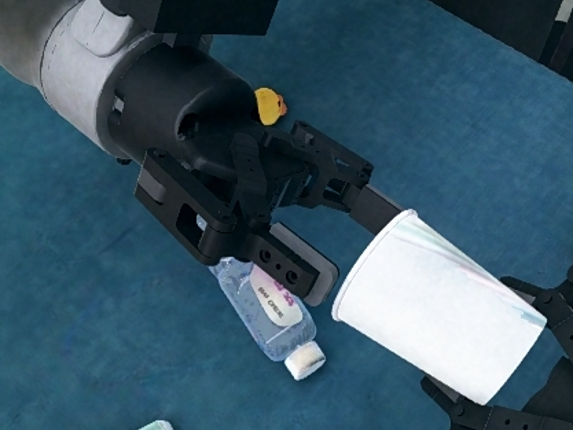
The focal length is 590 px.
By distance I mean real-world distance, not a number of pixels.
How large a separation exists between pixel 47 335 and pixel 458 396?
0.390 m

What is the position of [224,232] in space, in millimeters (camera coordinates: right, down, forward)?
(-26, 8, 257)

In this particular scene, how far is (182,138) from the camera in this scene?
12.12 inches

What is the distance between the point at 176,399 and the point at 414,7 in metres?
0.454

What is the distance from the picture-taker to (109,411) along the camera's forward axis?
0.501 metres

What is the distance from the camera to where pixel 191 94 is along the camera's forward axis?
0.310 m

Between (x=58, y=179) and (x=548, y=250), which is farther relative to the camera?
(x=58, y=179)

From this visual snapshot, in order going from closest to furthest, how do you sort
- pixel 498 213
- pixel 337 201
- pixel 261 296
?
pixel 337 201 → pixel 261 296 → pixel 498 213

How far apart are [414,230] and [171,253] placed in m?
0.322

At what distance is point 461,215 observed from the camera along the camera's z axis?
0.527 m

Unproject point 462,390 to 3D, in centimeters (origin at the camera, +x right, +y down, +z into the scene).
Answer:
(8.2, 8.2, 26.8)

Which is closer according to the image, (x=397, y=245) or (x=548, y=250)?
(x=397, y=245)

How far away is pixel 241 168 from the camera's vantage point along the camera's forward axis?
0.289 meters

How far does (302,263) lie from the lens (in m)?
0.261

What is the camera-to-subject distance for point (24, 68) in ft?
1.193

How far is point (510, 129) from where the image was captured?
55.3 centimetres

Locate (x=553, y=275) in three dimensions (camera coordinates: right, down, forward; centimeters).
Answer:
(22.9, 5.2, 49.3)

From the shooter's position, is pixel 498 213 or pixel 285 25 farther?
pixel 285 25

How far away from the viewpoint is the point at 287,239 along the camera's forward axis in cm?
26.6

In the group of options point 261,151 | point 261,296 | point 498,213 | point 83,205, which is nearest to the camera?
point 261,151

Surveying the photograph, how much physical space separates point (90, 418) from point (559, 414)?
0.393 metres

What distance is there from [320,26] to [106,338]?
37.7 centimetres

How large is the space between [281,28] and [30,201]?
0.308m
